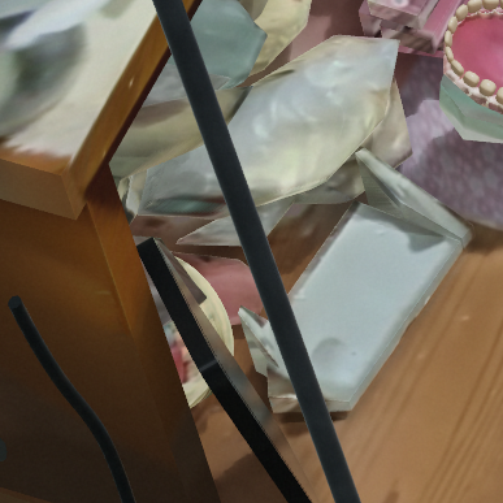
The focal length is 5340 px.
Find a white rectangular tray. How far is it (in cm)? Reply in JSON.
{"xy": [345, 283], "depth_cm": 226.4}
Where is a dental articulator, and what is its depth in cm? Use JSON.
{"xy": [485, 103], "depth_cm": 224.6}
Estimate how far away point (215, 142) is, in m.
1.81
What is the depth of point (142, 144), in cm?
221.4
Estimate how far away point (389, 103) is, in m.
2.31
